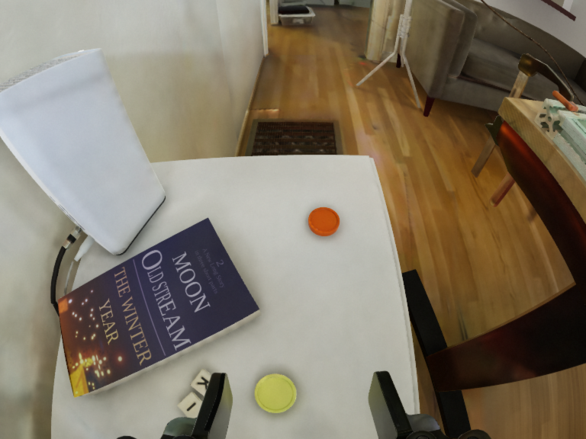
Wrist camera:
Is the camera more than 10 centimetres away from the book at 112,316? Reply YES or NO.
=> YES
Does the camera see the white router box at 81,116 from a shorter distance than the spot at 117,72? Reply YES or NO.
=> YES
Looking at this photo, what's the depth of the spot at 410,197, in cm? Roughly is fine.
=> 109
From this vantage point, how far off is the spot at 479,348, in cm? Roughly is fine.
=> 42
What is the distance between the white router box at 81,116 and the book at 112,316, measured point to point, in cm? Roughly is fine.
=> 17
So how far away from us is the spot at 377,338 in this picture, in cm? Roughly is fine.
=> 22
